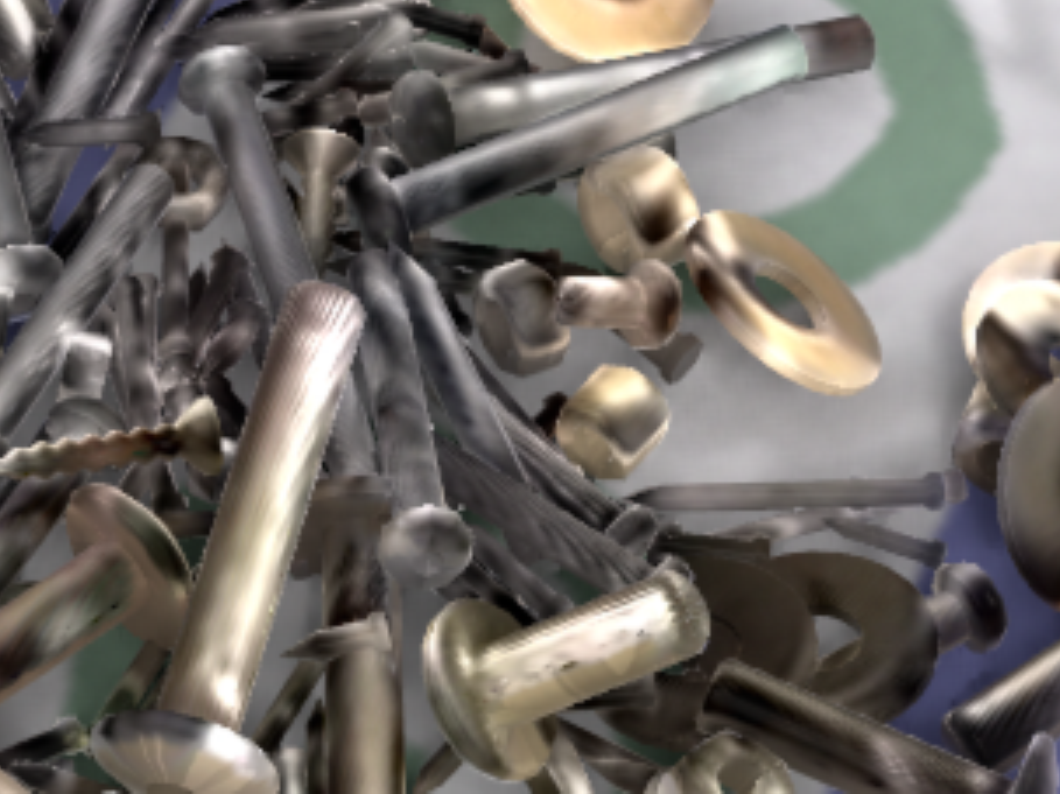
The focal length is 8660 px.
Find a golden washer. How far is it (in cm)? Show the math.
Pixel: (722, 281)
Endpoints: (699, 218), (867, 386)
Apparent size = √((867 - 699)² + (386 - 218)²) = 238 px
Real size ≈ 1.6 cm
Depth = focal length · real size / apparent size = 8660 · 1.6 / 238 = 58.2 cm
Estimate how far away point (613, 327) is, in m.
0.589
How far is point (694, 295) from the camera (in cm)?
60.1
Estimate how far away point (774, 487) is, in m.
0.586
